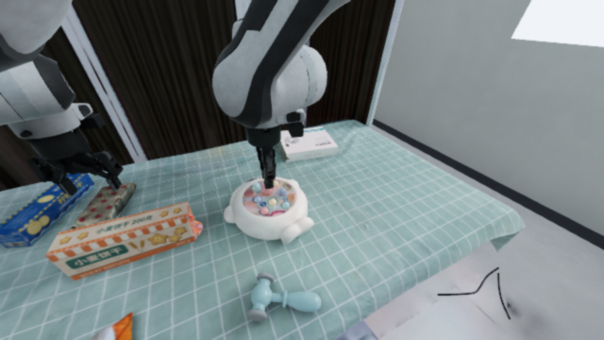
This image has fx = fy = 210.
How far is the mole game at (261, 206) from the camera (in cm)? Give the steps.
Actual span ≈ 20.6 cm
Edges: (230, 201), (307, 214)
Span in the image = √((307 − 230)² + (214 − 201)²) = 78 px
Distance from the camera = focal length × actual span / span in the image = 210 × 20.6 / 78 = 55.5 cm
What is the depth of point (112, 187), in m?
0.496
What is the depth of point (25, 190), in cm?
58.7
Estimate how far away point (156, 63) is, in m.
0.733
